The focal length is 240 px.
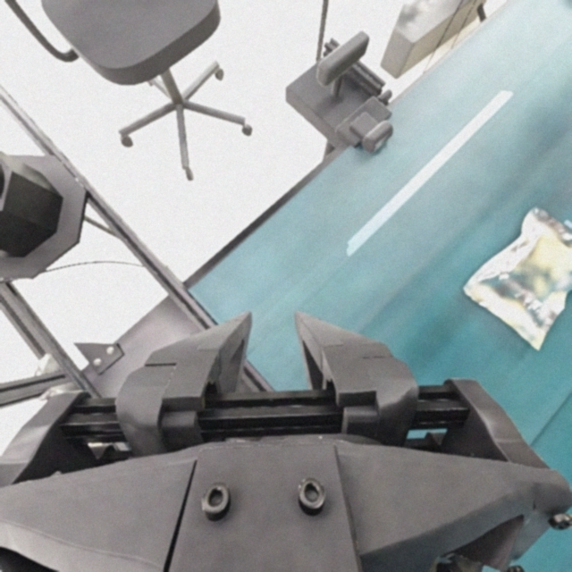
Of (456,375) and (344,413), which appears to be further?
(456,375)

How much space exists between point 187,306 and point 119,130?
4.087 feet

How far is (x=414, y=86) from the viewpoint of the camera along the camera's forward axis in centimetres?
41.1

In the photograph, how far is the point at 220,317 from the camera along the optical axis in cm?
33.3

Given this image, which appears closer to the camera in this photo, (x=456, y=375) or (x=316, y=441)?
(x=316, y=441)

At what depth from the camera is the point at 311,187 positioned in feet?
1.214

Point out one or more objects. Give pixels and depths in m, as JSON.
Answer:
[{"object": "silver bag", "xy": [515, 292], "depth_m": 0.335}]

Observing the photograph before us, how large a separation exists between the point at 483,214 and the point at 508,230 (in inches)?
1.67

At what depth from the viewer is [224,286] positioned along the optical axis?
0.342 metres

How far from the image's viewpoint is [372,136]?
35.7cm

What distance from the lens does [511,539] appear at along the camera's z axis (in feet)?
0.180

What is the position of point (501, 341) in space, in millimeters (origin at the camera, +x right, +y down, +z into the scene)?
(301, 78, 334)

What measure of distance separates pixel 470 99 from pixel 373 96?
0.162 meters

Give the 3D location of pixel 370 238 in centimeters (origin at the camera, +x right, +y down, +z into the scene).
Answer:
(12.6, -7.1, 35.7)

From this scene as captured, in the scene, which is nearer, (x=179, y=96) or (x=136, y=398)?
(x=136, y=398)

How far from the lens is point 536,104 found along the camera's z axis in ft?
1.315

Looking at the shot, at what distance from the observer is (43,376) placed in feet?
0.915

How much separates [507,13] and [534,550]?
0.832 meters
